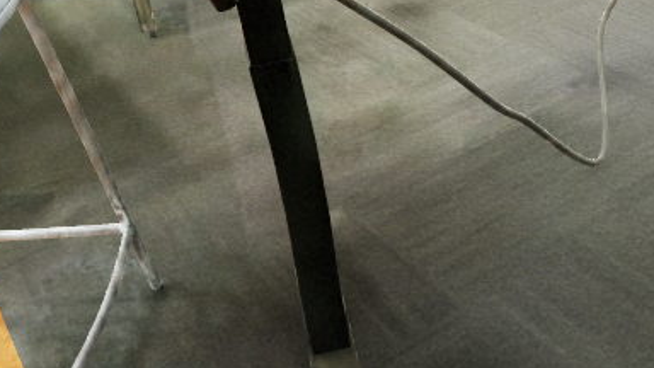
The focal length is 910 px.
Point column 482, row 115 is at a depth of 6.0 ft.
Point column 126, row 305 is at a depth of 5.0 ft.
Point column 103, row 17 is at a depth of 8.3 ft.
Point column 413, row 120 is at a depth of 6.1 ft.
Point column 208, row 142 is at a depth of 6.2 ft.
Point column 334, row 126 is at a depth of 6.1 ft.
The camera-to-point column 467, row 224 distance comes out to 5.1 ft.
